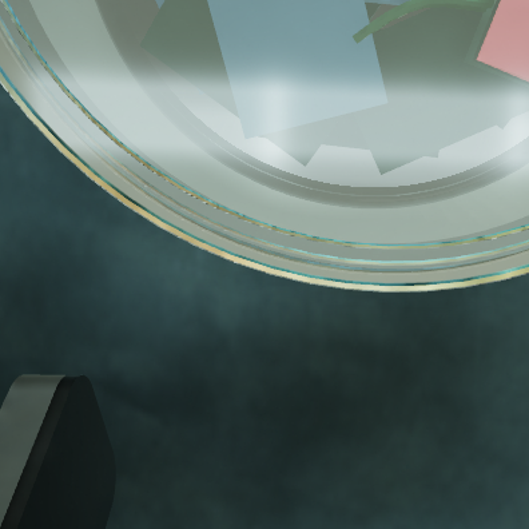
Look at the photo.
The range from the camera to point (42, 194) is fifteen centimetres.
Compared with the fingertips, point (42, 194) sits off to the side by six centimetres left.
